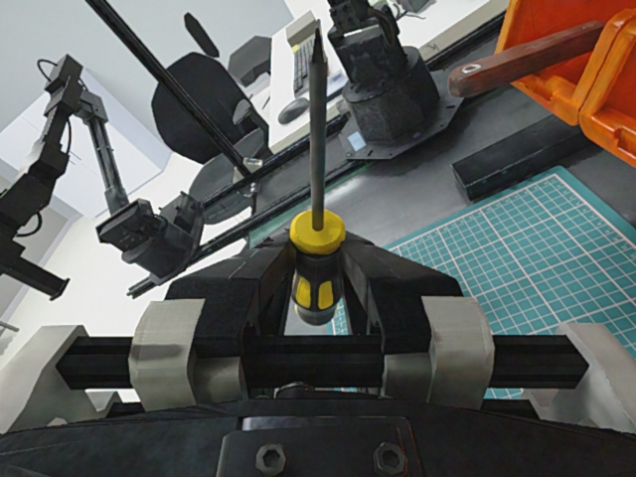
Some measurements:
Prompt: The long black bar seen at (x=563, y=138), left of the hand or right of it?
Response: Right.

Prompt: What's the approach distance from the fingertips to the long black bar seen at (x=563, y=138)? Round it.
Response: 8 inches.

